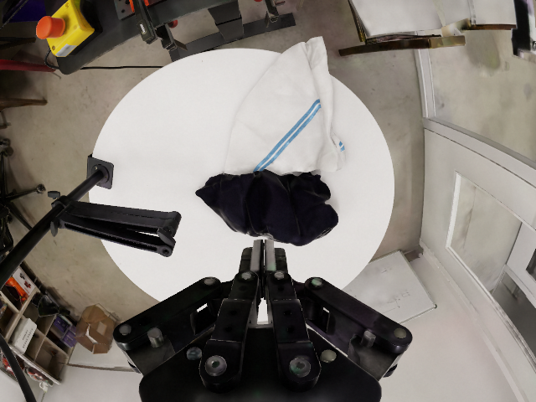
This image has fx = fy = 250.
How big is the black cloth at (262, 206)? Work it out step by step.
True span ≈ 31.1 cm
Endpoints: (205, 203), (334, 210)
Span in the image = √((334 - 205)² + (210 - 203)²) = 129 px
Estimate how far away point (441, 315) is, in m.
1.237
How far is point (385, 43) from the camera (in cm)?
75.0
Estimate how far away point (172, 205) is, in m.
0.622
